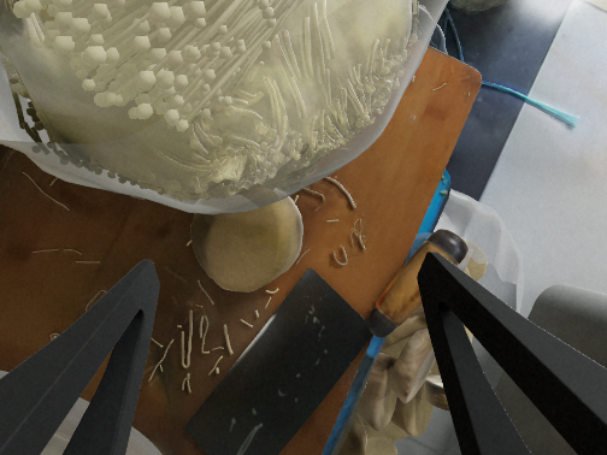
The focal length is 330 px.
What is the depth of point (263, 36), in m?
0.130
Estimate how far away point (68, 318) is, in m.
0.286
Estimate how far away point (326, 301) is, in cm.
28.6
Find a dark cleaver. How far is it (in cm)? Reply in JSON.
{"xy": [330, 341], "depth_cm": 28.5}
